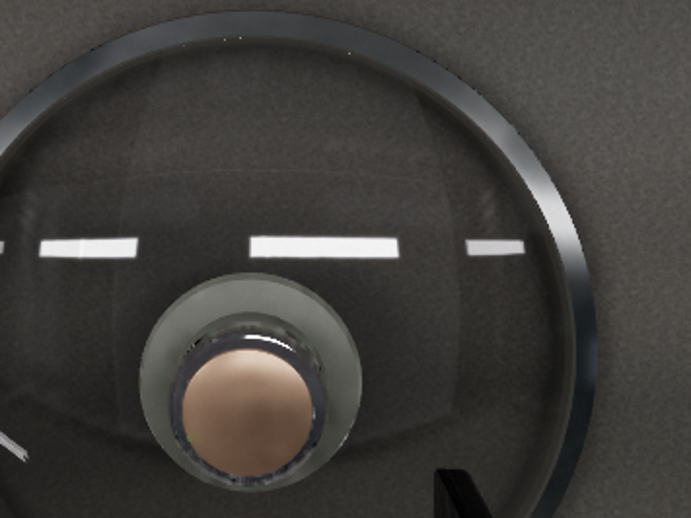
From the viewpoint of this photo, the clear glass pot lid near (382, 248) is 0.245 m away.
The distance from the camera to the spot at (674, 74) is 0.273 m.
The estimated depth of the spot at (320, 437) from the camera is 0.222 m.
The distance separating the spot at (641, 195) and the clear glass pot lid near (382, 248) is roughly 0.103 m.
As for the spot at (298, 308) and the spot at (641, 195), the farther away is the spot at (641, 195).
